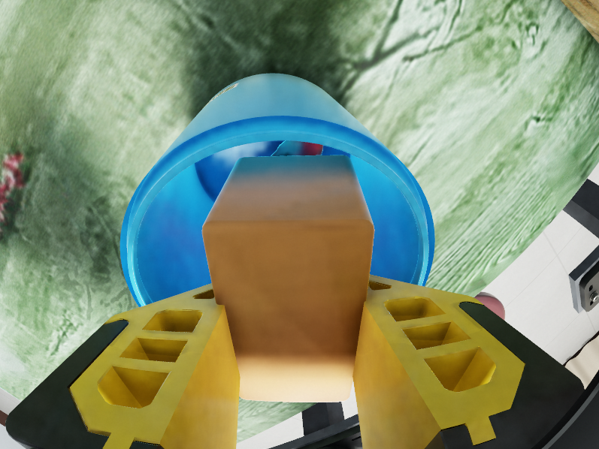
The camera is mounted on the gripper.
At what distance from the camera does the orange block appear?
73 mm.

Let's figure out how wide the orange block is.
34 mm.

